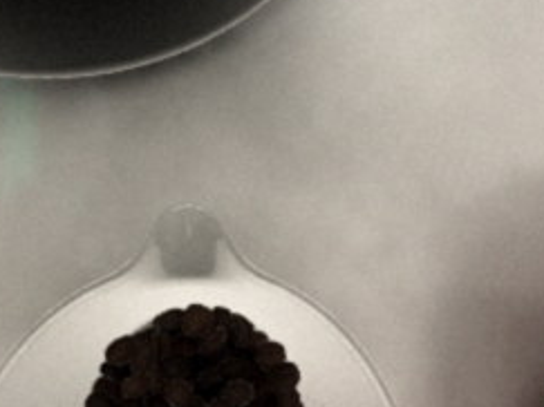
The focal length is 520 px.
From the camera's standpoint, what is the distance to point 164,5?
14.5 centimetres

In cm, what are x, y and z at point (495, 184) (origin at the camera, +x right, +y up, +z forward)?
(8.3, 0.9, 20.8)

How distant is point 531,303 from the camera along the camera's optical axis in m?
0.200

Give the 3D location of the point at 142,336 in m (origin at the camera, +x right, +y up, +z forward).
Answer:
(-0.041, -0.040, 0.161)

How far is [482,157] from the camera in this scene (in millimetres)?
210

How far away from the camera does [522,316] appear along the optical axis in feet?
0.652

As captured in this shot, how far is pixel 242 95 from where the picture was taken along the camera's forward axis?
0.203 m

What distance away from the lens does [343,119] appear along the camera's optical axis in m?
0.206

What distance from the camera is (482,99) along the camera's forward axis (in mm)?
215

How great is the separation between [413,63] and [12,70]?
6.02 inches

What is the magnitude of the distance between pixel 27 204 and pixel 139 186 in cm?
4.1

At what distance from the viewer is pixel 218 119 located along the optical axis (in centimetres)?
20.0

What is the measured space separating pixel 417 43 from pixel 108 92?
12.7 centimetres

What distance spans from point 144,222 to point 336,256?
2.79 inches

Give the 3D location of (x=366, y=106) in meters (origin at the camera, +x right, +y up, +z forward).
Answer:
(0.036, 0.040, 0.208)

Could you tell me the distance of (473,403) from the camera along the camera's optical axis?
0.191 m
